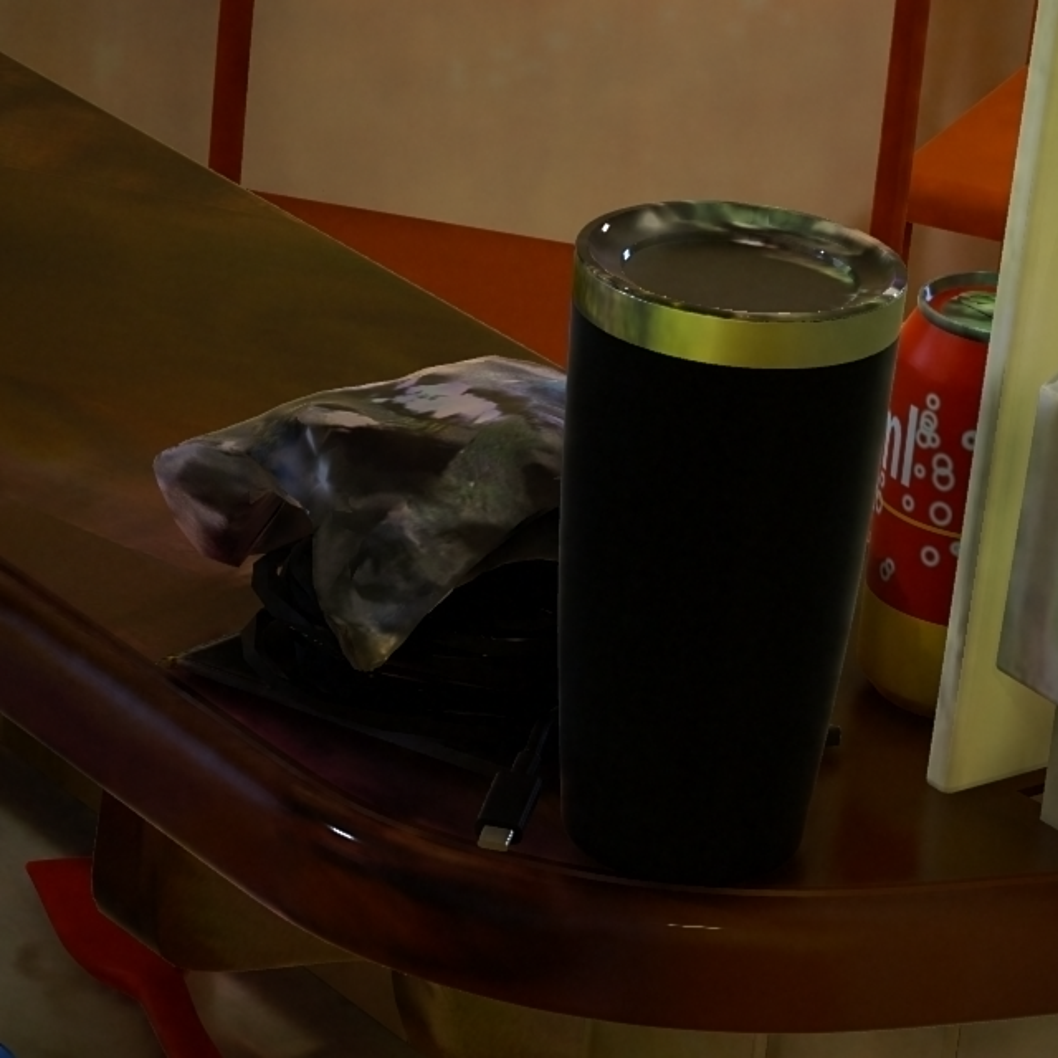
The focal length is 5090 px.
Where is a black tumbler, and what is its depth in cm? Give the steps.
Pixel: (748, 602)
Endpoints: (558, 561), (857, 591)
Size in the image = √((857 − 558)² + (591 − 561)²) = 301 px
Physical size ≈ 8.1 cm
Depth = focal length × physical size / size in the image = 5090 × 8.1 / 301 = 137.0 cm
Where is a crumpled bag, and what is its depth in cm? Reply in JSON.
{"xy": [435, 574], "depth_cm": 142.6}
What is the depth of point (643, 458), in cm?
133.9
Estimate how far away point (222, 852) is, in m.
1.454
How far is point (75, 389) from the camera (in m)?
1.683
